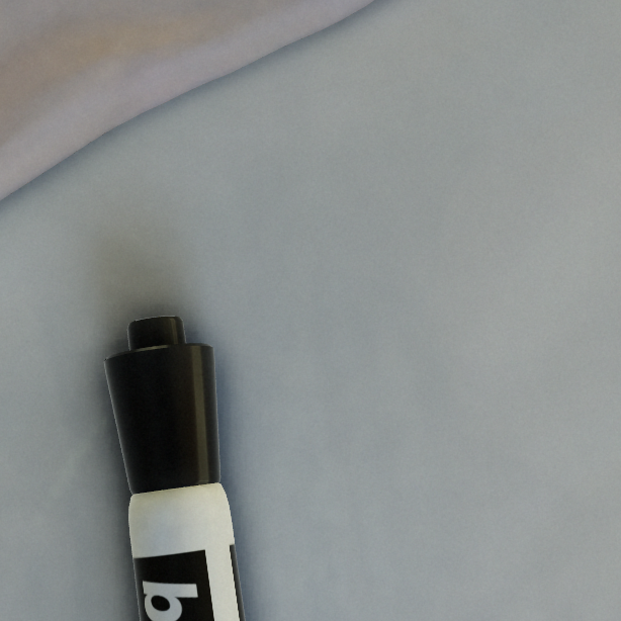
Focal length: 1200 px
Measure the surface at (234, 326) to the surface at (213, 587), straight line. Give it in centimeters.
Best guess: 4.8 cm.
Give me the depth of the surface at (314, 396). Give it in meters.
About 0.215 m from the camera.
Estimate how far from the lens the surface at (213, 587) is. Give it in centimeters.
Maybe 19.2 cm.
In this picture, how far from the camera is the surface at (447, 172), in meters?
Roughly 0.223 m from the viewpoint.
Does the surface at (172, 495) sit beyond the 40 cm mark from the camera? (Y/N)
N.
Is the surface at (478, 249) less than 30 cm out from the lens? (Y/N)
Y.
